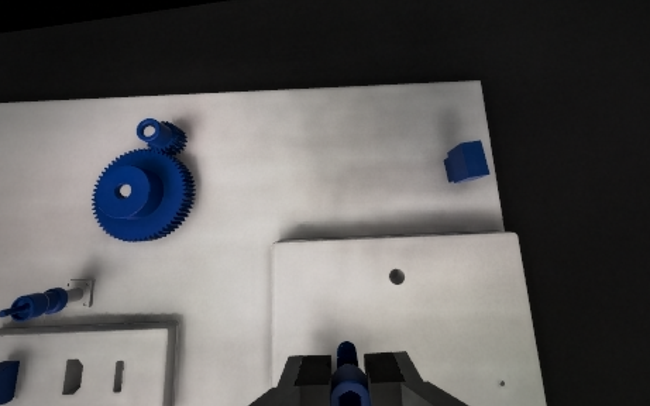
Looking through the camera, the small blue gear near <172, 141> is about 0.150 m away.
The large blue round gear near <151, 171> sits 0.147 m from the camera.
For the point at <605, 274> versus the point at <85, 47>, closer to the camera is the point at <605, 274>.
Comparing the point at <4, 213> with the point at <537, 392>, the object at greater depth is the point at <4, 213>.
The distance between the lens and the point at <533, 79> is 0.153 m.
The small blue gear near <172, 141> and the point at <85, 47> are 0.132 m apart.
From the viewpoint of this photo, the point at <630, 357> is 0.130 m away.
